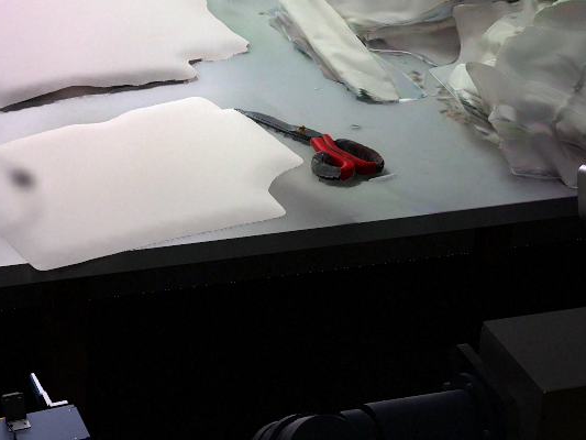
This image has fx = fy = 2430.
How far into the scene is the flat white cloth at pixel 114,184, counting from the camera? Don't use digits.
three hundred fifty centimetres
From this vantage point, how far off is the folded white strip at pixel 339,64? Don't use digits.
three hundred ninety centimetres
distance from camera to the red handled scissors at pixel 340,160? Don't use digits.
three hundred fifty-nine centimetres
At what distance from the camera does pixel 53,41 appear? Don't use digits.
three hundred eighty-eight centimetres
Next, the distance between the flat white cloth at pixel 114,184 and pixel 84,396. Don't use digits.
forty-five centimetres
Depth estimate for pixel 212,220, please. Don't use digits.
three hundred forty-three centimetres
